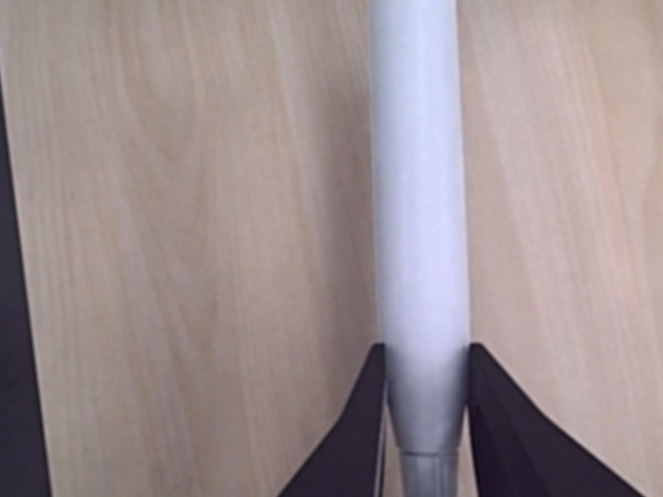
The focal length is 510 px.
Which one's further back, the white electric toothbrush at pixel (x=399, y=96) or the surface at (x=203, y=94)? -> surface at (x=203, y=94)
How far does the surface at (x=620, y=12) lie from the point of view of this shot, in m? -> 0.205
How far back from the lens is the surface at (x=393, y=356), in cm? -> 12.1
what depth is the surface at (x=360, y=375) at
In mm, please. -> 105
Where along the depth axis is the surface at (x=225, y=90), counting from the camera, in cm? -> 21.3
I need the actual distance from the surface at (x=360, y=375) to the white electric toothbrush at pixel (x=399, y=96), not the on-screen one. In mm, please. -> 70
